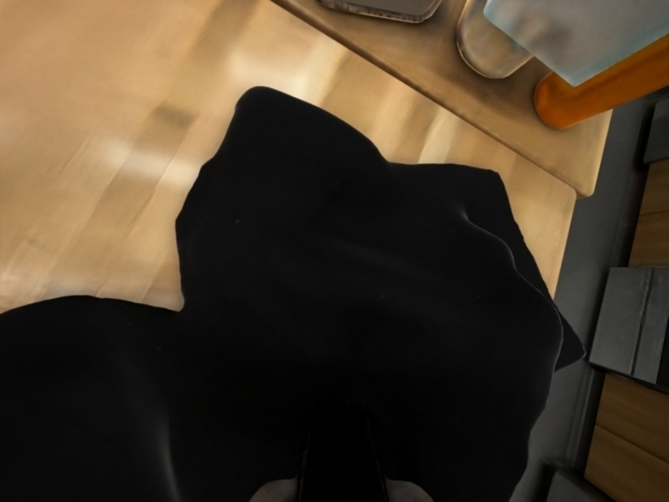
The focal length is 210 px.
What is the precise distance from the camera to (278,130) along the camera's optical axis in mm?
115

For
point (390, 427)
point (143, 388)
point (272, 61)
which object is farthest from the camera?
point (272, 61)

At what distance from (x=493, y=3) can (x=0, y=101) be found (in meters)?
0.336

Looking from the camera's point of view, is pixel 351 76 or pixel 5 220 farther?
pixel 351 76

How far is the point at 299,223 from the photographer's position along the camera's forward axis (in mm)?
113

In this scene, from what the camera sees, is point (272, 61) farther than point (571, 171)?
No

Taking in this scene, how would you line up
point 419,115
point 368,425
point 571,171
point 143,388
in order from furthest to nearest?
point 571,171
point 419,115
point 143,388
point 368,425

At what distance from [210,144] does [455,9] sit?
11.61 inches

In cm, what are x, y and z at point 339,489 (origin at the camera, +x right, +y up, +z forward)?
(0.2, -7.1, 6.1)

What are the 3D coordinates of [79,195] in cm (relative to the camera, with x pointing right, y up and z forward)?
(-17.4, 3.8, 14.0)

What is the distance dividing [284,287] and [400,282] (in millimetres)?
55

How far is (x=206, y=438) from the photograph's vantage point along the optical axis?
8.2 cm

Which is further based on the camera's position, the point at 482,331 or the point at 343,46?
the point at 343,46

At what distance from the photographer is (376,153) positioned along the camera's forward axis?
0.136 metres

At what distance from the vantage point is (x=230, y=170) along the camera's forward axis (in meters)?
0.121

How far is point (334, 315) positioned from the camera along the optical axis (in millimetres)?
100

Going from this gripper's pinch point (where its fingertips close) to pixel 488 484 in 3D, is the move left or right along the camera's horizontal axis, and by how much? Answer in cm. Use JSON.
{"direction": "right", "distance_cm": 5.4}

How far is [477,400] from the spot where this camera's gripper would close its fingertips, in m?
0.059

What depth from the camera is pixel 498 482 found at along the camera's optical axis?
2.92 inches

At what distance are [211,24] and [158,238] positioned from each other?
17.7 cm

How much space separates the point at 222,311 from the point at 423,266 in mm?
124

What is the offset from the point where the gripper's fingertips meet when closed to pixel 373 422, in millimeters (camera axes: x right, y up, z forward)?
(16, -13, 16)

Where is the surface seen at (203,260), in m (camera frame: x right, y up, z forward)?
(-0.072, -0.005, 0.113)

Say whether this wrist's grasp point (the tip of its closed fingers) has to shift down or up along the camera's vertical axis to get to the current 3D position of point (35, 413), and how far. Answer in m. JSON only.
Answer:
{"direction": "down", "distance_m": 0.026}

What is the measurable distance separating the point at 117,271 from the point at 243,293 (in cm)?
10.6

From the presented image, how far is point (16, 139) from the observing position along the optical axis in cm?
13.5

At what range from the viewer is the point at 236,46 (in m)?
0.169
